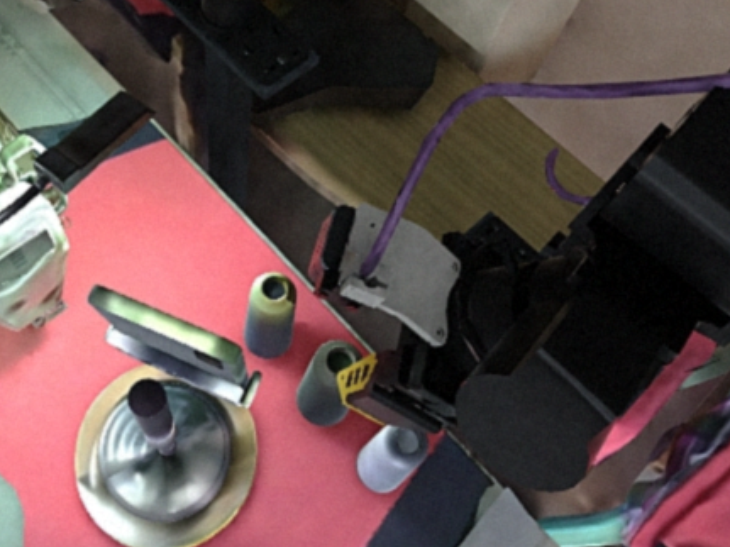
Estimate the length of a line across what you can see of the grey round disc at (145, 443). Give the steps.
Real size ≈ 14.7 cm
Edges: (81, 425), (253, 474)
Apparent size = √((253 - 81)² + (474 - 425)²) = 179 px
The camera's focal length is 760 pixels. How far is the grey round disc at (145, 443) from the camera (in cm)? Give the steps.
Depth = focal length · real size / apparent size = 760 · 14.7 / 179 = 62.4 cm
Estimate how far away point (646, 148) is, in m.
0.311
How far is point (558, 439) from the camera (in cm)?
29.5
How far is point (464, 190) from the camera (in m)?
1.167
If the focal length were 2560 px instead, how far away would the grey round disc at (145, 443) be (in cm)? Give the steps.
Depth = focal length · real size / apparent size = 2560 · 14.7 / 179 = 210.2 cm
